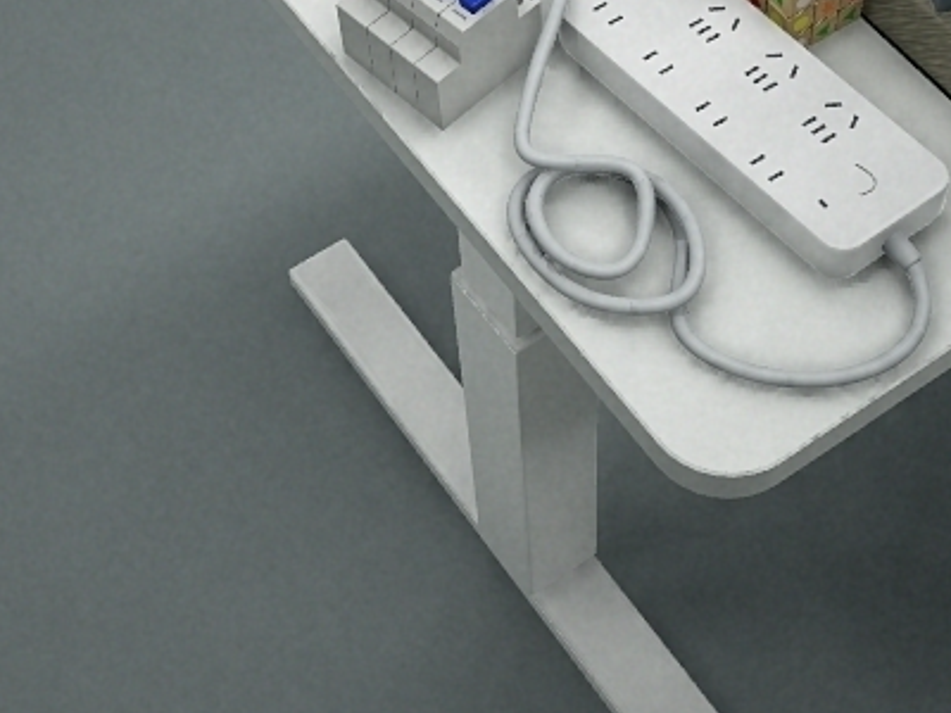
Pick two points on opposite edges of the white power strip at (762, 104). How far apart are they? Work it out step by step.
Real size ≈ 8.5 cm
Opposite edges: (705, 173), (808, 50)
Size in pixels = √((808 - 705)² + (173 - 50)²) = 160 px
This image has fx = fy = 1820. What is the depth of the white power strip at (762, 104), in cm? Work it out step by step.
Distance = focal length · real size / size in pixels = 1820 · 8.5 / 160 = 96.7 cm
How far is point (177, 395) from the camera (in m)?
1.71
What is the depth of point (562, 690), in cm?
151.7
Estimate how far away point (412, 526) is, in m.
1.61
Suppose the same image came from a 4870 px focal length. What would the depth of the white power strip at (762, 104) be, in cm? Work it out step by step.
Distance = focal length · real size / size in pixels = 4870 · 8.5 / 160 = 258.7 cm
